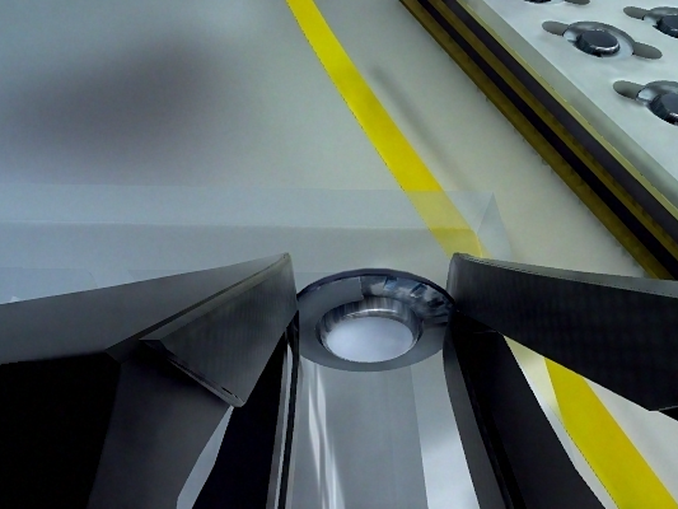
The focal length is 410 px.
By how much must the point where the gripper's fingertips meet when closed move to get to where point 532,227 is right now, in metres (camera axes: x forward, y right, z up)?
(0.098, 0.075, 0.017)

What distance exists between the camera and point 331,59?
0.233 meters

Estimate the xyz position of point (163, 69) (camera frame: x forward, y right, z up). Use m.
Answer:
(0.219, -0.096, 0.101)

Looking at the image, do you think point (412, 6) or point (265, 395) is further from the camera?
point (412, 6)

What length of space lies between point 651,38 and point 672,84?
33 mm

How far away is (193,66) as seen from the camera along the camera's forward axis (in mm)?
222

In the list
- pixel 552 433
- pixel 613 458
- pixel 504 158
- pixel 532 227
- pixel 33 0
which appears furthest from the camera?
pixel 33 0

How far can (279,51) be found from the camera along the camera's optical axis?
234mm

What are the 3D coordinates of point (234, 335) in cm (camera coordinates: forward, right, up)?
(2.7, -0.7, -0.5)

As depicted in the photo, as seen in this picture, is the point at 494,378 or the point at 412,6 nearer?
the point at 494,378

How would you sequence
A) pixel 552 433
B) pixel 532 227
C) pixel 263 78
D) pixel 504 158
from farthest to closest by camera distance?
pixel 263 78, pixel 504 158, pixel 532 227, pixel 552 433

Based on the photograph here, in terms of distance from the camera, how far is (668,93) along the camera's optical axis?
17.9 centimetres

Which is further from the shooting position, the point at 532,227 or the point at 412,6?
the point at 412,6

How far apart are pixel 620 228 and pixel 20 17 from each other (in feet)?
1.118

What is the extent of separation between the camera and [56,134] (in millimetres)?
187

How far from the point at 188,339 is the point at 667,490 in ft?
0.528

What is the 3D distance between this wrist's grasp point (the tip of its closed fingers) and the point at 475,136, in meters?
0.154

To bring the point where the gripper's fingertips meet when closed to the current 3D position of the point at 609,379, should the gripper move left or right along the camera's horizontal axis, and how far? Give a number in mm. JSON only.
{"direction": "right", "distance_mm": 18}

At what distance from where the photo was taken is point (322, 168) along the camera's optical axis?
0.186 m

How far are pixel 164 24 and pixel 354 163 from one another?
15.8 centimetres

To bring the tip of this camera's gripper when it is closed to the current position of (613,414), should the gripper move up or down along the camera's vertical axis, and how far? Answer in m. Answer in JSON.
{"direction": "down", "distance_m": 0.045}

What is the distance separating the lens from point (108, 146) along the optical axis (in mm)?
185

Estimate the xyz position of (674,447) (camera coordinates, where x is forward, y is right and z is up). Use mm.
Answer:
(132, 102, -59)

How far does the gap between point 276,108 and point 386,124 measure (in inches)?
2.19

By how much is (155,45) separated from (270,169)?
0.395 ft

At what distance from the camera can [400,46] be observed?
0.800 feet

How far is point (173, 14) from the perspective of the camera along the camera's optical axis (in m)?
0.249
